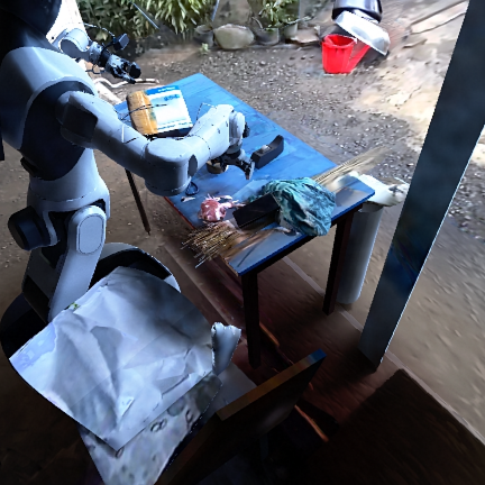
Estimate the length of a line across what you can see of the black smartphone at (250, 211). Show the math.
Real size ≈ 15.0 cm
Edge pixels: (235, 220), (275, 199)
Size in pixels = √((275 - 235)² + (220 - 199)²) = 45 px
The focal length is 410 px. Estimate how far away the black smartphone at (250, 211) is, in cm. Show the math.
Distance from the camera = focal length × real size / size in pixels = 410 × 15.0 / 45 = 136.7 cm
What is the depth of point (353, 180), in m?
1.506
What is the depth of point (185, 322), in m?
1.396
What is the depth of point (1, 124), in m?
1.097
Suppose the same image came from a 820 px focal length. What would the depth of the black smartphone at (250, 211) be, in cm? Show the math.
Distance from the camera = focal length × real size / size in pixels = 820 × 15.0 / 45 = 273.3 cm
